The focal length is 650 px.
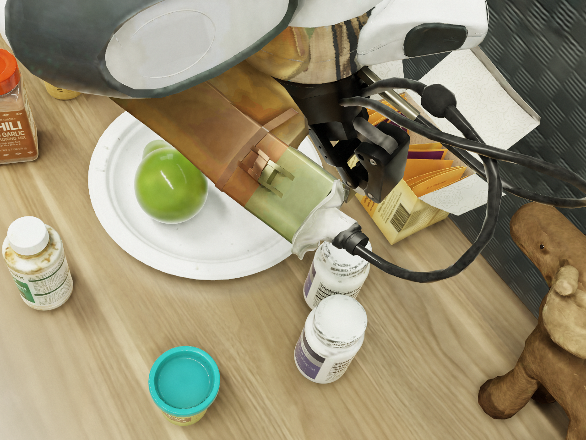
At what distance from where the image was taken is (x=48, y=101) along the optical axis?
2.129 feet

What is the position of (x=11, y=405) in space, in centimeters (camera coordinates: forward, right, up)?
(49.0, -21.3, -14.0)

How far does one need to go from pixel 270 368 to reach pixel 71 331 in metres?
0.165

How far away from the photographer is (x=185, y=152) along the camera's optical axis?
12.68 inches

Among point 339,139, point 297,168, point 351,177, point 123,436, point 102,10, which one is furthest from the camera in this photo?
point 123,436

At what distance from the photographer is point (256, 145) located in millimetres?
311

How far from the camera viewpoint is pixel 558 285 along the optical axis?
42.6 centimetres

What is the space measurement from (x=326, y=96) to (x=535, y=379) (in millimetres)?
284

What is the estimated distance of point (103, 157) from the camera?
1.957 feet

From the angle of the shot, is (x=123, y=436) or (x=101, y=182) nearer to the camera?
(x=123, y=436)

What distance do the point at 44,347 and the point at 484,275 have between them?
15.54 inches

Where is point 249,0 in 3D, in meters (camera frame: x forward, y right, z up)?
(0.220, -0.015, 0.074)

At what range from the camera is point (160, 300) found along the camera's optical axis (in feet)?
1.815

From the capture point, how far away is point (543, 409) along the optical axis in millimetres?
551

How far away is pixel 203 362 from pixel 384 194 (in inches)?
7.15

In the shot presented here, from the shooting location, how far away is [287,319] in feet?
1.841
